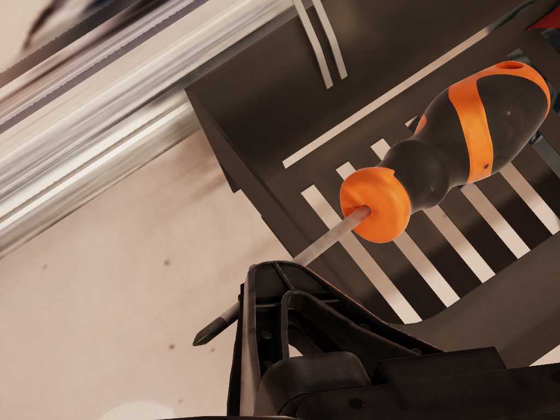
I'm trying to figure out if point (x=260, y=243) or point (x=326, y=79) is closer to the camera. Which?
=> Point (x=326, y=79).
Quick one: depth of point (x=532, y=15), in cm?
=> 75.3cm.
Identify the one closer to the camera: point (x=448, y=164) or point (x=242, y=238).
=> Point (x=448, y=164).
Where along the depth axis is point (x=547, y=333), counting from the camera, in cm?
=> 70.2cm.
Give me the depth of point (x=546, y=141). In cm, please.
=> 88.7cm.
